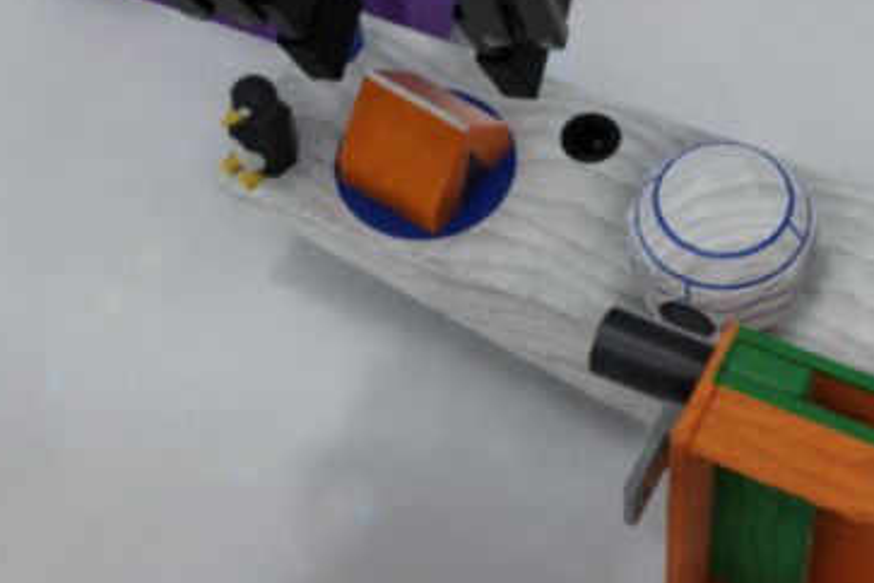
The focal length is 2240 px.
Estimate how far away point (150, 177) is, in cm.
57.0
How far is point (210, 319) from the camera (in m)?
0.55
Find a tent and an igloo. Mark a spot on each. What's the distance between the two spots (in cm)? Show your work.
Tent: pixel (410, 167), depth ≈ 49.7 cm
Igloo: pixel (716, 198), depth ≈ 46.7 cm
Offset in the image plane ≈ 6.5 cm
Depth offset = 49.7 − 46.7 = 3.0 cm
Straight-line distance = √(offset in the image plane² + depth offset²) = √(6.5² + 3.0²) = 7.2 cm
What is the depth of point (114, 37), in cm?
59.4
